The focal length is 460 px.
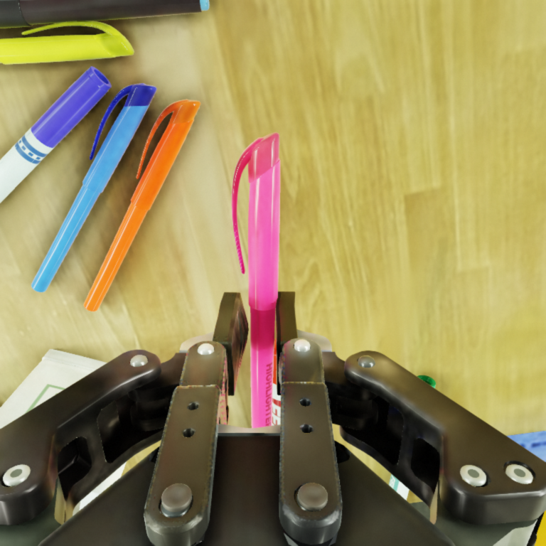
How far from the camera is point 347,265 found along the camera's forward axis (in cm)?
27.4

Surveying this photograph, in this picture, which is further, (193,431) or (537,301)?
(537,301)

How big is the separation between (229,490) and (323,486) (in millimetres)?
21

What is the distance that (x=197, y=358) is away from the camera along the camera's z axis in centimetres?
13.6

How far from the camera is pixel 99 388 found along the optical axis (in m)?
0.123

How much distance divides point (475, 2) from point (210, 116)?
0.139 m

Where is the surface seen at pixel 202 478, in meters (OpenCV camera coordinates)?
(-0.014, 0.041, 0.092)

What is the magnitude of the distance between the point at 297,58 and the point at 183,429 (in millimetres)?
193

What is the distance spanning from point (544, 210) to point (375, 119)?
0.110 m

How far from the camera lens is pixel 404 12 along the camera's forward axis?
22.2cm

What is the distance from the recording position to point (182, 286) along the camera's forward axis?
280mm

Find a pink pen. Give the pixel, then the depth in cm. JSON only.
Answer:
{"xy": [259, 318], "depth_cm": 17.5}

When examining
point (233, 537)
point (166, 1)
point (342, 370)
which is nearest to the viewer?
point (233, 537)

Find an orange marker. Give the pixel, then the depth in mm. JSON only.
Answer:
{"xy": [95, 299], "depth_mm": 273}

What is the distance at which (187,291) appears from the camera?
28.2 cm

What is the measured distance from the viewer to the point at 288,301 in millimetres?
172

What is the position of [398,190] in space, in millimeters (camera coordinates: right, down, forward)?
(69, -46, 256)

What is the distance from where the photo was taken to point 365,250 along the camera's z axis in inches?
10.63

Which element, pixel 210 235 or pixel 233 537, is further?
pixel 210 235
